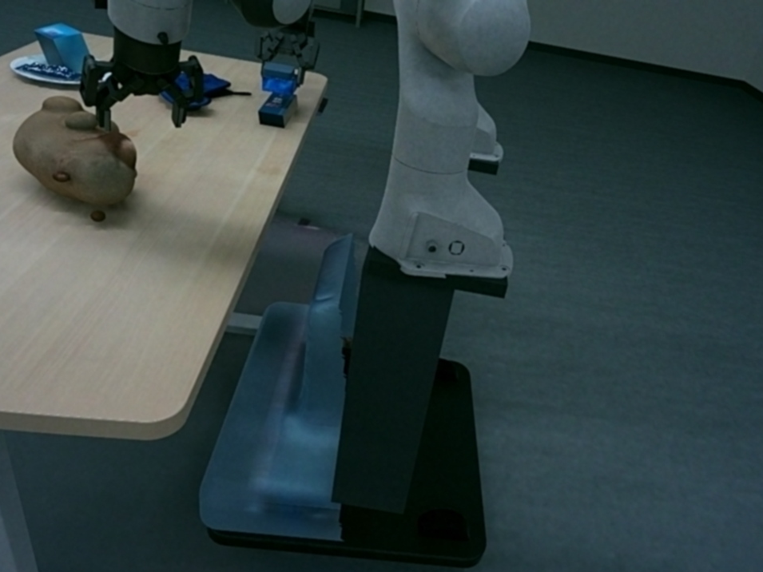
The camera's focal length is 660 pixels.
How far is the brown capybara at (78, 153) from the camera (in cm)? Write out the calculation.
Physical size ≈ 18.3 cm
Endpoints: (23, 122), (134, 185)
Size in pixels = √((134 - 23)² + (185 - 122)²) = 128 px
Distance = focal length · physical size / size in pixels = 660 · 18.3 / 128 = 94.4 cm
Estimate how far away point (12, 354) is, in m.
0.687
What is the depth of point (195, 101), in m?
0.886
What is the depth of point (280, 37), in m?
1.402
